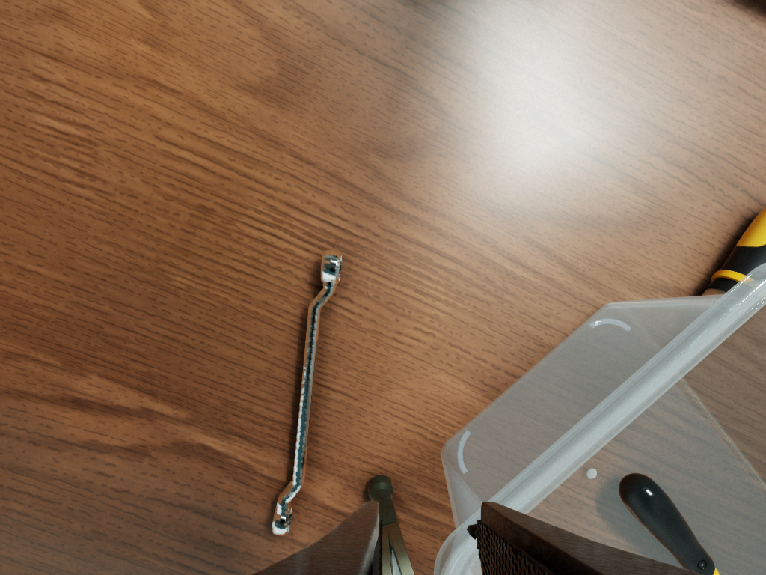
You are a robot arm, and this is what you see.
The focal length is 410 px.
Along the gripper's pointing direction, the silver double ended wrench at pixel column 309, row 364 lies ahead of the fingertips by 0.140 m.
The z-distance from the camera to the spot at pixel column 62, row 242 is 0.226 m.
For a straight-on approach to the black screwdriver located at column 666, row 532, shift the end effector 0.154 m right and 0.095 m down.
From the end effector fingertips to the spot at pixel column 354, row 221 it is 0.179 m.
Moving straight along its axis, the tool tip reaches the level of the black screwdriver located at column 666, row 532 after 0.146 m.
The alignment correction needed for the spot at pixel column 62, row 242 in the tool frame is 0.188 m left and 0.072 m up.
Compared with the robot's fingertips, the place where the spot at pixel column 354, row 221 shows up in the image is higher.
